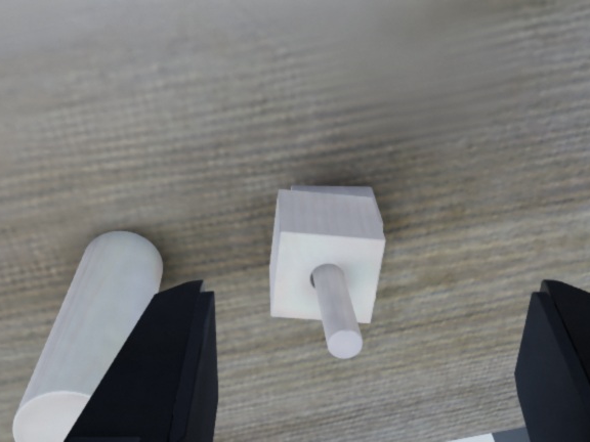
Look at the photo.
How far from the camera would you say the light wooden cube seen at (310,216) is?
(A) 219 mm
(B) 143 mm
(A) 219 mm
Depth reading at the spot at (136,249)?
(A) 50 mm
(B) 87 mm
(C) 264 mm
(D) 151 mm
(C) 264 mm
In this picture, how far from the camera is the thin wooden rod seen at (345,339)?
(A) 285 mm
(B) 183 mm
(B) 183 mm
I need to know: is the spot at (430,440) nearer the camera than the spot at (403,84) is?
(A) No
(B) Yes
(A) No
The spot at (58,129) closer than the spot at (202,358)?
(A) No
(B) Yes
(A) No
Distance of the spot at (196,54) from the lens?
(A) 244 mm
(B) 1227 mm
(C) 418 mm
(D) 716 mm
(A) 244 mm
Find the depth of the spot at (496,406).
(A) 133 mm
(B) 319 mm
(C) 206 mm
(D) 495 mm
(B) 319 mm
The thin wooden rod seen at (345,339) from the light wooden cube seen at (310,216), distance?
(A) 121 mm
(B) 48 mm
(C) 76 mm
(B) 48 mm
